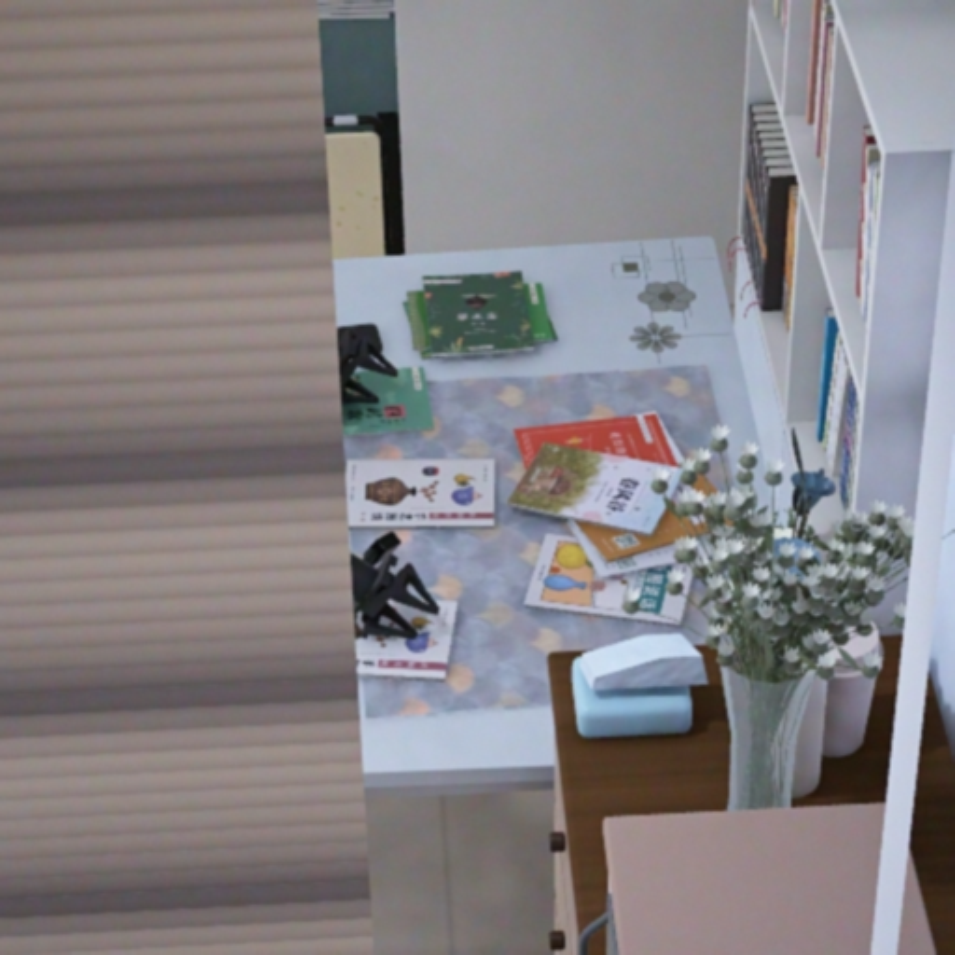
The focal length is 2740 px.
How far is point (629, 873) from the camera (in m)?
2.861
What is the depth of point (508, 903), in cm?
452.7
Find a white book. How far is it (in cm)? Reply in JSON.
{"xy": [463, 489], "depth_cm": 419.0}
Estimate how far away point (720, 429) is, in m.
2.851
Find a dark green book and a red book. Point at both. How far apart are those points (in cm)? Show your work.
Dark green book: at (484, 314), depth ≈ 455.3 cm
Red book: at (627, 442), depth ≈ 426.3 cm
Difference across the image ≈ 31.1 cm
Depth difference = 455.3 - 426.3 = 29.0 cm
Straight-line distance = √(difference across the image² + depth difference²) = √(31.1² + 29.0²) = 42.5 cm
